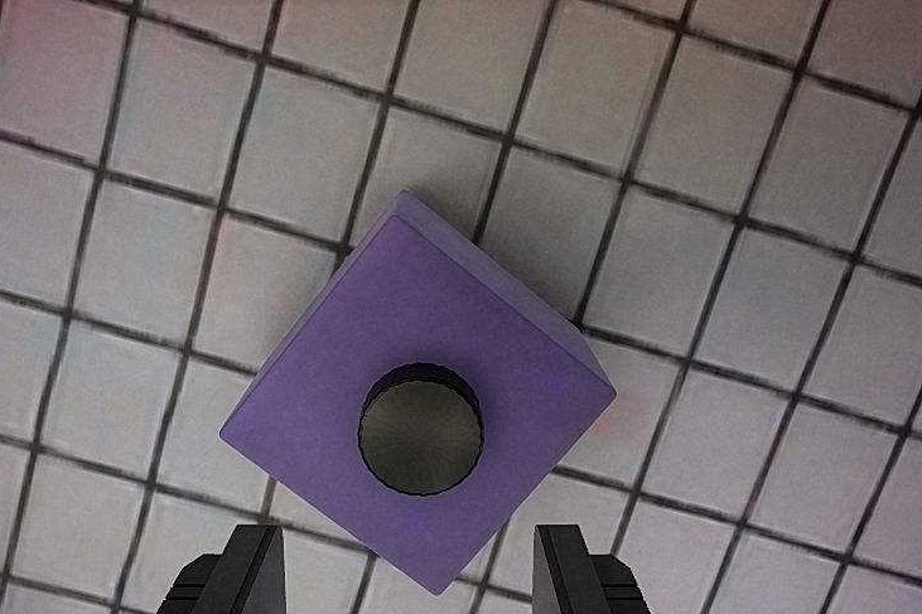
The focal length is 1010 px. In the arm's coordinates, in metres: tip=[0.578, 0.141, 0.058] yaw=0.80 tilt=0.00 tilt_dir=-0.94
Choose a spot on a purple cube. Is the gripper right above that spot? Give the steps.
Purple cube: at (435, 269)
Where the gripper would land: (417, 436)
Offset right in the image ≈ 0.004 m
Offset up in the image ≈ 0.037 m
Image right, in the arm's axes = (cos(yaw), sin(yaw)) = (cos(0.80), sin(0.80)) = (0.697, 0.717)
Image up, in the arm's axes = (-sin(yaw), cos(yaw)) = (-0.717, 0.697)
Move = offset right × image right + offset up × image up = 0.004 × (0.697, 0.717) + 0.037 × (-0.717, 0.697) = (-0.024, 0.029) m
Target = tip + move = (0.578, 0.141) + (-0.024, 0.029) = (0.554, 0.170) m
Distance to move = √((-0.024)² + 0.029²) = 0.038 m
Lined up (within 0.02 m)? 0.038 ≥ 0.02, so no
